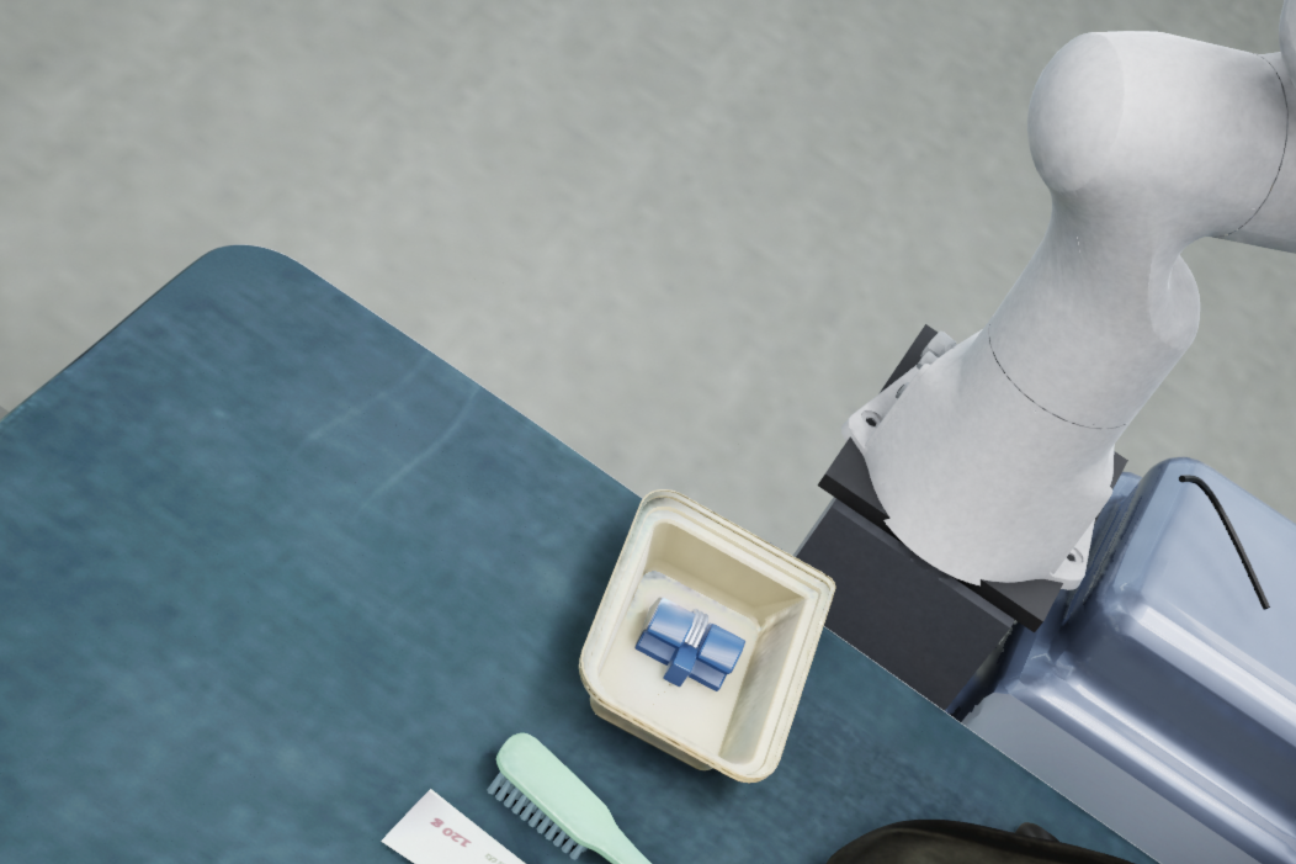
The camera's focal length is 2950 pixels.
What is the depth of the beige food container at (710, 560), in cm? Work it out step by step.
Real span ≈ 13.2 cm
Edge pixels: (602, 596), (806, 678)
Apparent span = √((806 - 602)² + (678 - 596)²) = 220 px
Distance = focal length · real span / apparent span = 2950 · 13.2 / 220 = 177.0 cm
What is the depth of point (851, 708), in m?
1.799
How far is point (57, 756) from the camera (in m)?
1.533
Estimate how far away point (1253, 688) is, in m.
1.930
